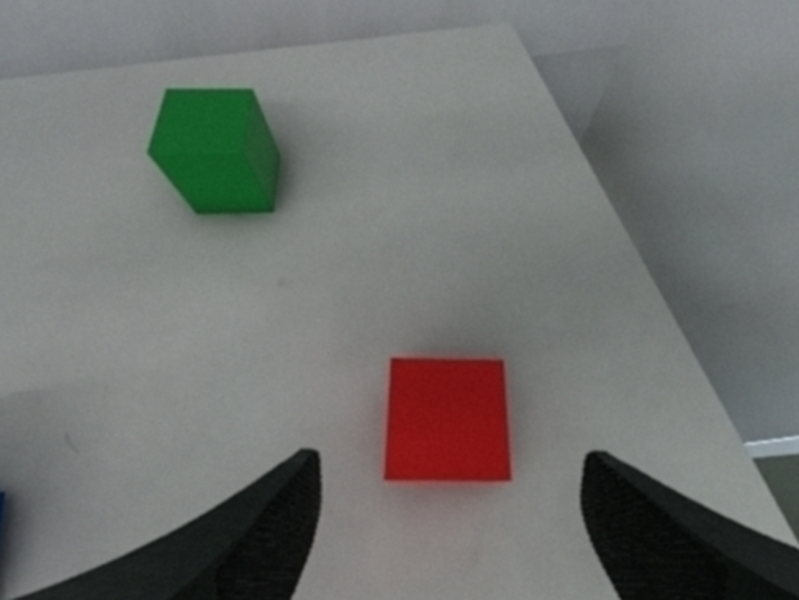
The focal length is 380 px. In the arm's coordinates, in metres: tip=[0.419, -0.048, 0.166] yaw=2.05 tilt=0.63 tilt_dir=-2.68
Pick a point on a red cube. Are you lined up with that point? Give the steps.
Red cube: at (433, 446)
Going straight down, the gripper lands at: (438, 487)
Offset right in the picture: about -0.004 m
Offset up in the picture: about 0.014 m
Picture right, in the arm's axes = (cos(yaw), sin(yaw)) = (cos(2.05), sin(2.05)) = (-0.461, 0.887)
Picture up, in the arm's axes = (-sin(yaw), cos(yaw)) = (-0.887, -0.461)
Move = offset right * picture right + offset up * picture up = -0.004 * (-0.461, 0.887) + 0.014 * (-0.887, -0.461) = (-0.011, -0.010) m
Target = tip + move = (0.419, -0.048) + (-0.011, -0.010) = (0.408, -0.058) m
Length of the move = sqrt((-0.011)^2 + (-0.010)^2) = 0.015 m
Lined up (within 0.02 m)? 0.015 < 0.02, so yes
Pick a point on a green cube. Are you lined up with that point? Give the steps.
Green cube: at (225, 127)
Going straight down, the gripper lands at: (438, 487)
Offset right in the picture: about -0.119 m
Offset up in the picture: about 0.181 m
Picture right, in the arm's axes = (cos(yaw), sin(yaw)) = (cos(2.05), sin(2.05)) = (-0.461, 0.887)
Picture up, in the arm's axes = (-sin(yaw), cos(yaw)) = (-0.887, -0.461)
Move = offset right * picture right + offset up * picture up = -0.119 * (-0.461, 0.887) + 0.181 * (-0.887, -0.461) = (-0.106, -0.189) m
Target = tip + move = (0.419, -0.048) + (-0.106, -0.189) = (0.313, -0.237) m
Length of the move = sqrt((-0.106)^2 + (-0.189)^2) = 0.217 m
Lined up (within 0.02 m)? 0.217 >= 0.02, so no
